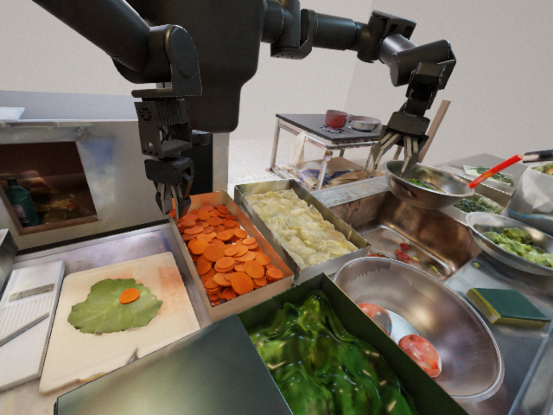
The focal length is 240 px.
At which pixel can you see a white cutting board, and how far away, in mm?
(95, 360), 340 mm

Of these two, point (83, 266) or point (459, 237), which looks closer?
point (83, 266)

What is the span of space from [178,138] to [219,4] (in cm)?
30.5

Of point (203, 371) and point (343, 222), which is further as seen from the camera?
point (343, 222)

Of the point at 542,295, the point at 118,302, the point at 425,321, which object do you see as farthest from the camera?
the point at 542,295

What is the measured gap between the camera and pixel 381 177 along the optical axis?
3.654ft

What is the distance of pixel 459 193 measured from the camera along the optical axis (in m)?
0.930

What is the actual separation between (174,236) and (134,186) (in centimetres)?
121.3

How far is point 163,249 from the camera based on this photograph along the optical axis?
0.550 metres

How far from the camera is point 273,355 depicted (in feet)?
0.903

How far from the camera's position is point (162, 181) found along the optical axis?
19.62 inches

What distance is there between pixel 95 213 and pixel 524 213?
85.09 inches

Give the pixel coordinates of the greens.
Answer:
(358,376)

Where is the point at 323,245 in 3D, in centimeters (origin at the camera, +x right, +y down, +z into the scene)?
(11.6, 9.5, 59.9)

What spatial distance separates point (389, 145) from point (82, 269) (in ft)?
2.250

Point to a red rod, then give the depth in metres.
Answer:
[518, 157], 0.450 metres

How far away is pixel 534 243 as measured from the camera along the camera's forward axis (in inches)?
28.94

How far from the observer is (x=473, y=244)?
2.701ft

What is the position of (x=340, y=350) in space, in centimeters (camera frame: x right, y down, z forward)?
(7.7, 17.0, 29.0)

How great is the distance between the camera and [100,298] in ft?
1.365
